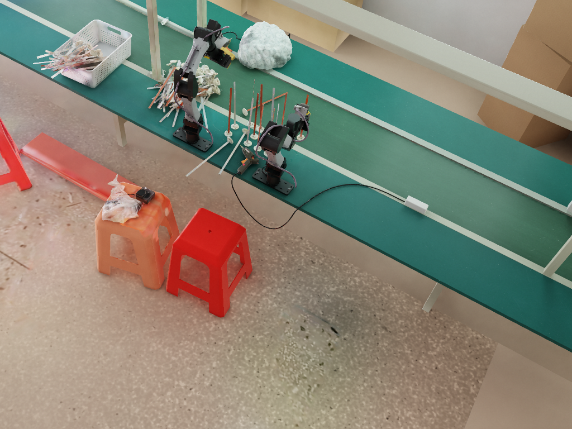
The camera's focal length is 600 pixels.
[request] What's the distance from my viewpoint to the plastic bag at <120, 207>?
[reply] approx. 2.96 meters
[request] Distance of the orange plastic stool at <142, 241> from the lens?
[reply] approx. 2.99 meters
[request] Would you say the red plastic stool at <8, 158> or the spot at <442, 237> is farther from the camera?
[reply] the red plastic stool at <8, 158>
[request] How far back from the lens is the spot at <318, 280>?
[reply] approx. 3.43 meters
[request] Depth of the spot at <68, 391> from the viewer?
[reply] approx. 2.91 meters
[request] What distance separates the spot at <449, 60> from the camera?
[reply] approx. 2.02 meters
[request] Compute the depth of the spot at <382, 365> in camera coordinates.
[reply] approx. 3.15 meters
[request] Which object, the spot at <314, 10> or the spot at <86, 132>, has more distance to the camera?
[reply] the spot at <86, 132>
